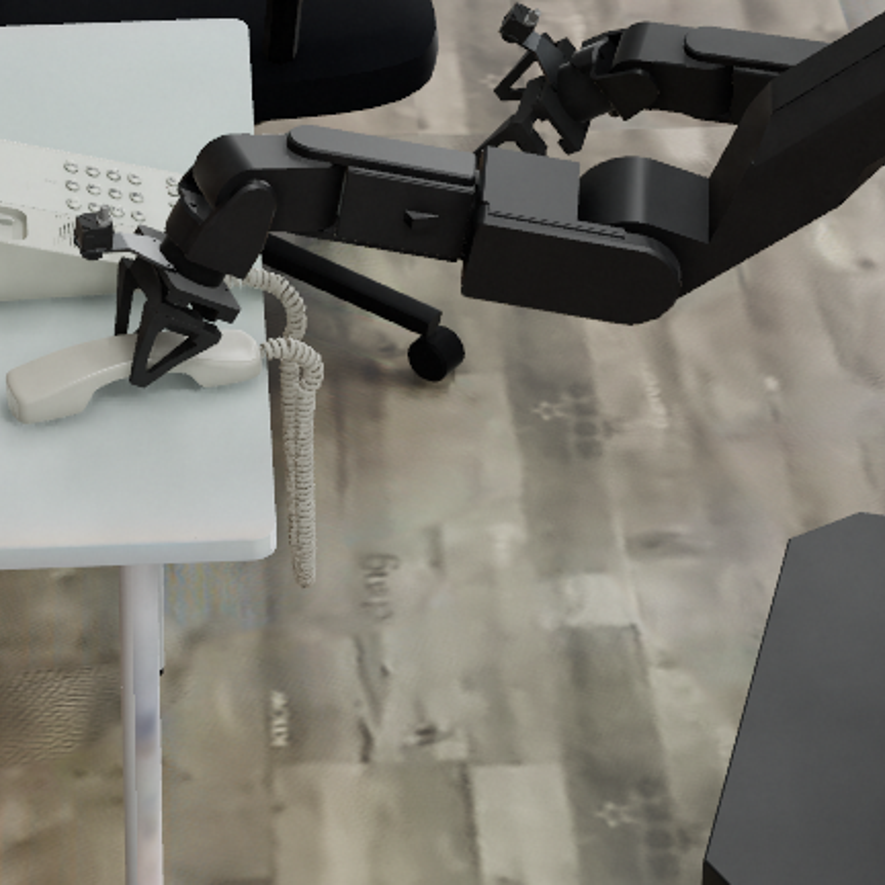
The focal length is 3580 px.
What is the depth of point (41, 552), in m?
2.714
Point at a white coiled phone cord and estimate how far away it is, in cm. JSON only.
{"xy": [298, 496], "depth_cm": 299.8}
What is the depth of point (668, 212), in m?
2.781
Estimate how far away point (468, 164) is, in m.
2.800
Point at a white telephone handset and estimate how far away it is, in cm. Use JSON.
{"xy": [82, 371], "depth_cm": 283.2}
